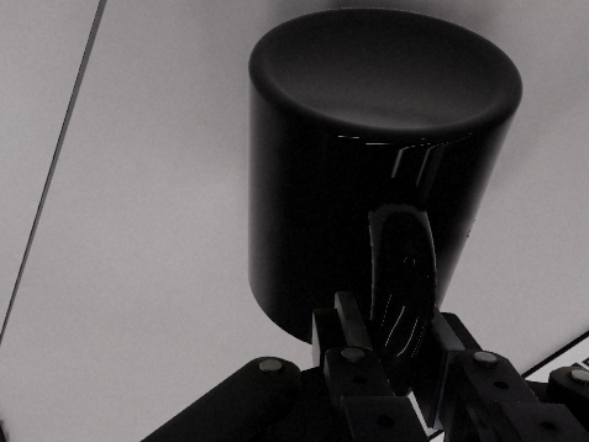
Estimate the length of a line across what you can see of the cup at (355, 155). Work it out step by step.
Real span ≈ 12.2 cm
Opposite edges: (289, 334), (410, 11)
Span in the image = √((410 − 289)² + (334 − 11)²) = 345 px
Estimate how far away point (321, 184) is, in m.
0.16
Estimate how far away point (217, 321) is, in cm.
33.0
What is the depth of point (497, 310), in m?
0.32
